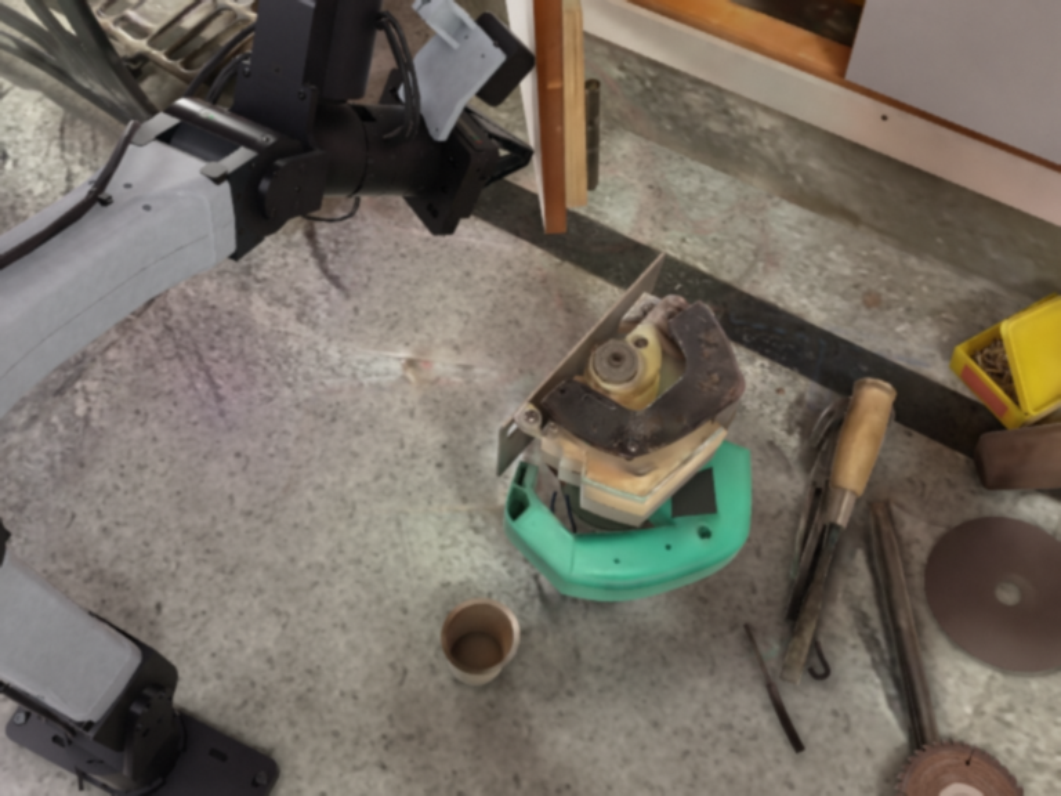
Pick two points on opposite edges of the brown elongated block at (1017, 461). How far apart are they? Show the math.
Physical span: about 4.8 cm
Opposite edges: (1017, 428), (1018, 489)
Span in pixels = sqrt((1018 - 1017)^2 + (489 - 428)^2) = 61 px
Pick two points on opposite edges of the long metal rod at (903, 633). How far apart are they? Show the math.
Physical span: about 18.7 cm
Opposite edges: (876, 503), (927, 744)
Span in pixels = sqrt((927 - 876)^2 + (744 - 503)^2) = 246 px
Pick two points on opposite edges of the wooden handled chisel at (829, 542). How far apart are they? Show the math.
Physical span: about 24.6 cm
Opposite edges: (789, 682), (878, 378)
Span in pixels = sqrt((878 - 789)^2 + (682 - 378)^2) = 317 px
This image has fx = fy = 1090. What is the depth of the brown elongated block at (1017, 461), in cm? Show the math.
Distance from the camera = focal length * physical span / span in pixels = 1090 * 4.8 / 61 = 85.8 cm
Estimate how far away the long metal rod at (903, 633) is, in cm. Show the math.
Distance from the camera = focal length * physical span / span in pixels = 1090 * 18.7 / 246 = 82.9 cm
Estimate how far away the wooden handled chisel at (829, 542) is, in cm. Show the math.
Distance from the camera = focal length * physical span / span in pixels = 1090 * 24.6 / 317 = 84.6 cm
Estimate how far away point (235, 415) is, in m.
0.945
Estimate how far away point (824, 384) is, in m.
0.941
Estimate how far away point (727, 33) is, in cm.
93.4
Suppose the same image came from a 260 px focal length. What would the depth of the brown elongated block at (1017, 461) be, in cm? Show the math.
Distance from the camera = focal length * physical span / span in pixels = 260 * 4.8 / 61 = 20.5 cm
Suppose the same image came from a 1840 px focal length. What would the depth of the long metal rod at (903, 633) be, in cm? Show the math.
Distance from the camera = focal length * physical span / span in pixels = 1840 * 18.7 / 246 = 139.9 cm
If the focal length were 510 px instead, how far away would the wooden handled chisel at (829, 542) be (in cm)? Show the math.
Distance from the camera = focal length * physical span / span in pixels = 510 * 24.6 / 317 = 39.6 cm
